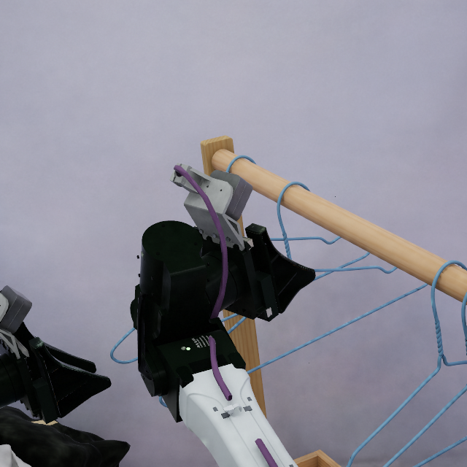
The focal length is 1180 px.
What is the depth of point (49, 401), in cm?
135.5
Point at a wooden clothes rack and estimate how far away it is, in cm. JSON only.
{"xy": [413, 258], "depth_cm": 115.9}
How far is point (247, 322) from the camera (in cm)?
159.6
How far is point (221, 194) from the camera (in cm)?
115.3
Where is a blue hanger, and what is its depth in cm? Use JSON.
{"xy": [422, 384], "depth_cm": 115.8}
